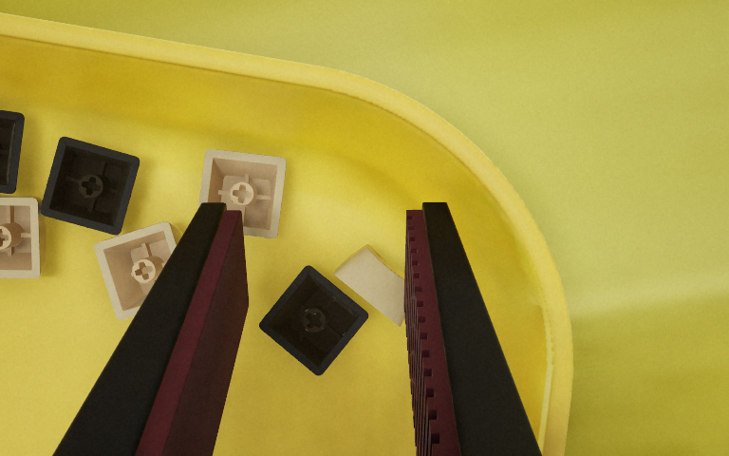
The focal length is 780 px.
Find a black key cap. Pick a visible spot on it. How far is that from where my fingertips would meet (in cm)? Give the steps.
Where the fingertips would meet: at (324, 262), depth: about 14.7 cm
Black key cap: at (334, 320), depth: about 17.8 cm
Ahead = object depth - fingertip depth = 17.8 - 14.7 = 3.1 cm
Right of the fingertips: about 0.1 cm
Down from the fingertips: about 1.5 cm
Total distance = sqrt(ahead^2 + right^2 + down^2) = sqrt(3.1^2 + 0.1^2 + 1.5^2) = 3.4 cm
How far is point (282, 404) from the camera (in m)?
0.181
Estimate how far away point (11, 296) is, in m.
0.180
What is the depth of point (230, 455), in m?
0.181
